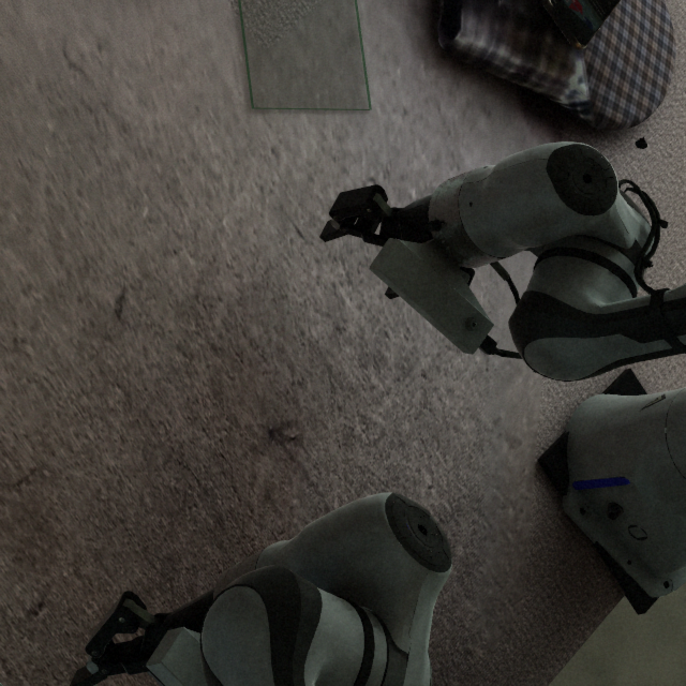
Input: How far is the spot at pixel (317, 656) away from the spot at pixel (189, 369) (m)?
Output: 0.73 metres
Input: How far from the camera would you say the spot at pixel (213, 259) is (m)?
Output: 2.57 metres
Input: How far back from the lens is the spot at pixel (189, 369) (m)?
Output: 2.52 metres
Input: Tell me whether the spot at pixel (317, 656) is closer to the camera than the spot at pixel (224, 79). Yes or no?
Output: yes
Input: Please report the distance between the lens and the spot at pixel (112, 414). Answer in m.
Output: 2.46 metres
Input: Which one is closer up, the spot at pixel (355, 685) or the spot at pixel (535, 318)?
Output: the spot at pixel (355, 685)
